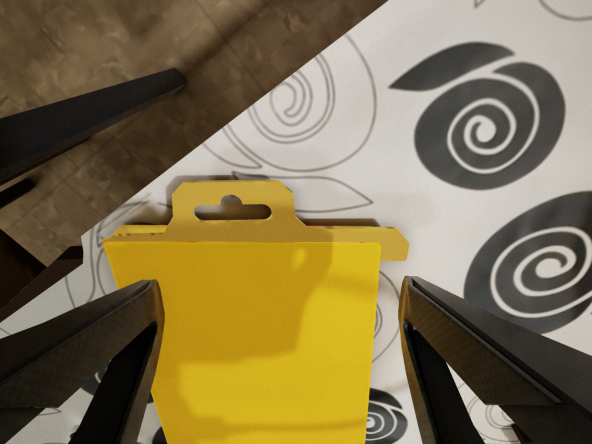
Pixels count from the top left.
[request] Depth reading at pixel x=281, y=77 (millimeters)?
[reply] around 898 mm
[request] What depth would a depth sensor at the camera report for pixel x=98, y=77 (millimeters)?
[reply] around 900 mm
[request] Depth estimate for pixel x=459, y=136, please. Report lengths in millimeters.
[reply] around 141 mm
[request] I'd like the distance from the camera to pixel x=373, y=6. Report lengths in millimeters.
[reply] around 832 mm
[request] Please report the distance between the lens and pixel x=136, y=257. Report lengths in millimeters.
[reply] around 148 mm
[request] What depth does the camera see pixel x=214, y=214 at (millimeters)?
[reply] around 156 mm
